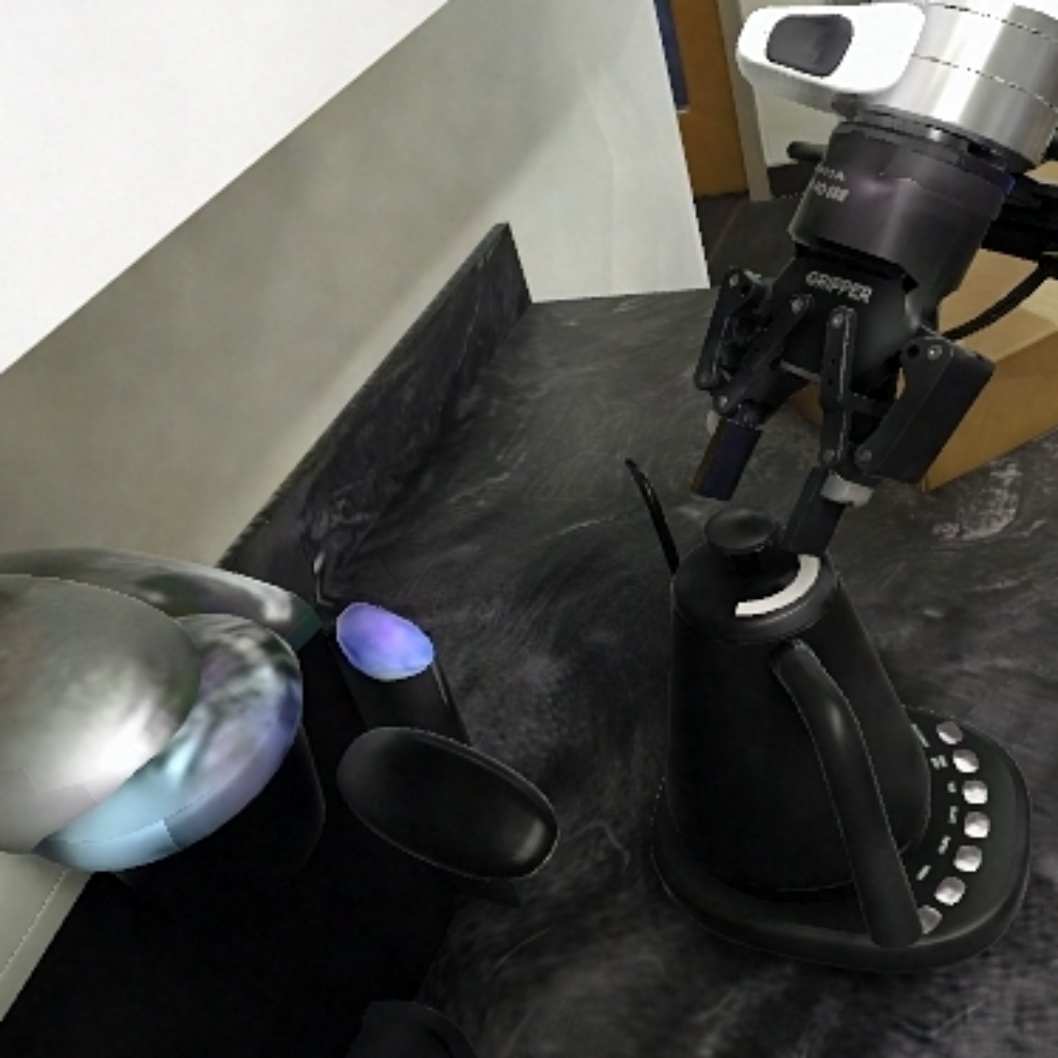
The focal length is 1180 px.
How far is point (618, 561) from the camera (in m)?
0.906
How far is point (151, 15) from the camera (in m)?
0.385
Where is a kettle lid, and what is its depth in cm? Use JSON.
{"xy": [711, 598], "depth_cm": 54.7}
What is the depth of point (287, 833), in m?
0.465
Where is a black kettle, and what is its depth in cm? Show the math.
Location: (751, 796)
Opposite edges: (667, 760), (927, 760)
Size in pixels = 927 - 667 = 260 px
Actual size: about 12.8 cm
Distance = focal length * actual size / size in pixels = 1180 * 12.8 / 260 = 58.1 cm
